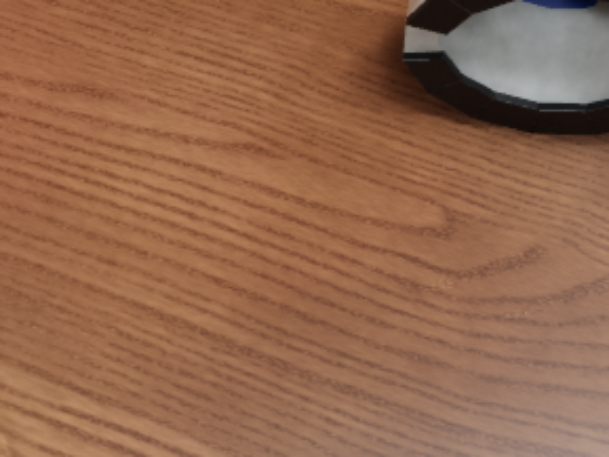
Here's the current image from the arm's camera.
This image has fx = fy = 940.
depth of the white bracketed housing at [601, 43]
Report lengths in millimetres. 382 millimetres, roughly.
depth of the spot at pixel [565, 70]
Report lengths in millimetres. 386 millimetres, roughly.
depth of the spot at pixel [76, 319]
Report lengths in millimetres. 346 millimetres, roughly.
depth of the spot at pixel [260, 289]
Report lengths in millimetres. 356 millimetres, roughly.
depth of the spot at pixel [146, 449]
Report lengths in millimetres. 326 millimetres, roughly.
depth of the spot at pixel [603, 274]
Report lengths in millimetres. 369 millimetres, roughly.
